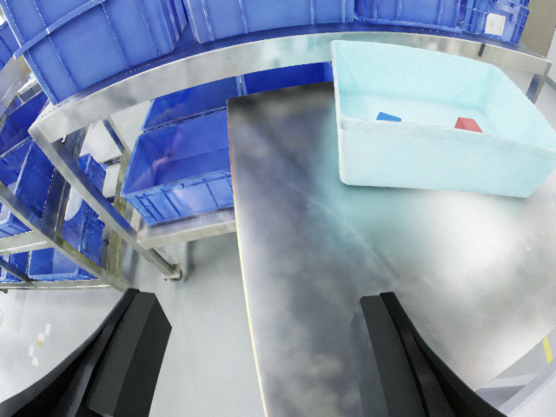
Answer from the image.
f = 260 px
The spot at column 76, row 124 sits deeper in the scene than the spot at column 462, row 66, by 3.2in.
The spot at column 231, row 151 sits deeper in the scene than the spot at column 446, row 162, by 4.9in.
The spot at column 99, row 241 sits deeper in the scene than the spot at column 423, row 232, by 31.2in.
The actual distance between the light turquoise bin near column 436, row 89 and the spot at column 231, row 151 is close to 15.2in.
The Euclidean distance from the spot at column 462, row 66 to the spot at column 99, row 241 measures 57.8in.
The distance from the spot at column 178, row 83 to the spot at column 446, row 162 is 17.6in.
